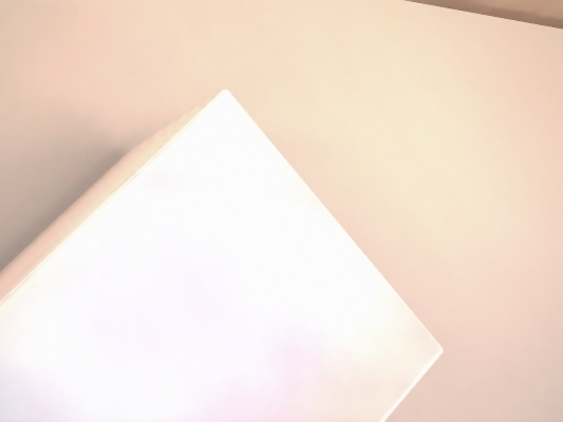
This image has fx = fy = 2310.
Looking at this photo, is the point at x=101, y=93 or the point at x=67, y=361 farther from where the picture was taken?
Answer: point at x=101, y=93
What's the depth to the point at x=111, y=120? In centimetres, please. Roughly is fine. Leave out the unit.
Answer: 109
Say the depth of the point at x=120, y=147. In centimetres, please. Roughly is fine. Leave out the unit.
Answer: 109
